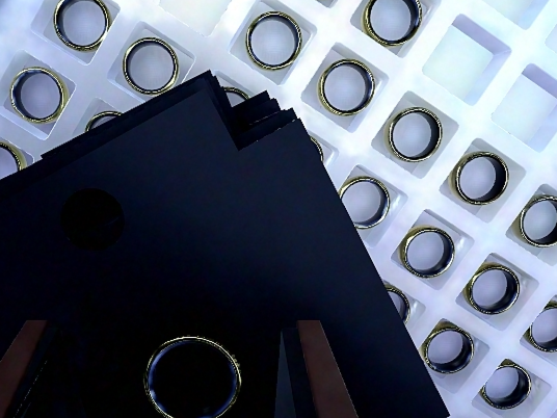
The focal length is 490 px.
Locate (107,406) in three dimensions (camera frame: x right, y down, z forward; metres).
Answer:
(-0.044, 0.050, 0.120)

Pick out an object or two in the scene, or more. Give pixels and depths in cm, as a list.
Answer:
- ring (214,408): 11.6 cm

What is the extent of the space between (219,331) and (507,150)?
0.515 feet

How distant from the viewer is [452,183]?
225mm

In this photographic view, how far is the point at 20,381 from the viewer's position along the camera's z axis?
0.073 m

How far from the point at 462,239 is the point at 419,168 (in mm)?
39

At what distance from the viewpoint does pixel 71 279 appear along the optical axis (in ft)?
0.372

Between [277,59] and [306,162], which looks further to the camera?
[277,59]

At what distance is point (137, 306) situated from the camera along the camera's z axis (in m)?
0.117

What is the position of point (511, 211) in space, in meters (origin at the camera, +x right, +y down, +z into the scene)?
(0.098, 0.001, 0.223)

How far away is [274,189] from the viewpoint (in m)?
0.116

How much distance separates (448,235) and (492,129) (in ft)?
0.157

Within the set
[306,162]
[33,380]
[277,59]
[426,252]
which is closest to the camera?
[33,380]

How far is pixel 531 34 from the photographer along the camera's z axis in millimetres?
212

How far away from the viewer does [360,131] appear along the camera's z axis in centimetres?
20.9

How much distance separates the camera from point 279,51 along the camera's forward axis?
21.2 cm

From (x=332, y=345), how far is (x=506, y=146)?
138 mm

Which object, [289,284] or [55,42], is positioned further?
[55,42]
